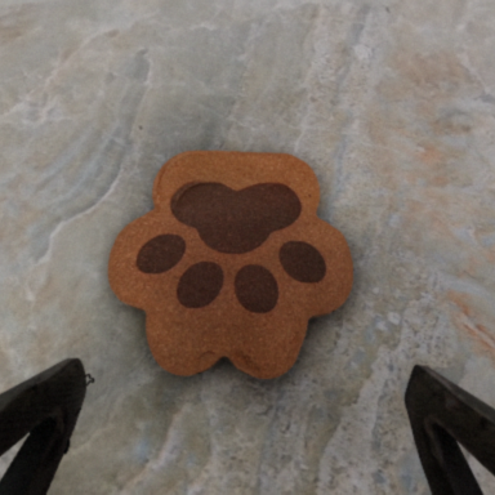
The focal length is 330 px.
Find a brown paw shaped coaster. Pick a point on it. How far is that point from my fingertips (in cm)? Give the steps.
Where the fingertips would meet: at (244, 377), depth ~ 9.5 cm
Brown paw shaped coaster: at (252, 248), depth ~ 16.2 cm
Ahead = object depth - fingertip depth = 16.2 - 9.5 = 6.7 cm
Right of the fingertips ~ 0.2 cm
Down from the fingertips ~ -3.8 cm
Total distance = sqrt(ahead**2 + right**2 + down**2) = sqrt(6.7**2 + 0.2**2 + (-3.8)**2) = 7.7 cm
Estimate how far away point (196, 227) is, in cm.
16.7
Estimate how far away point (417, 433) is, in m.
0.09
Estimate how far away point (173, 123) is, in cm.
20.5
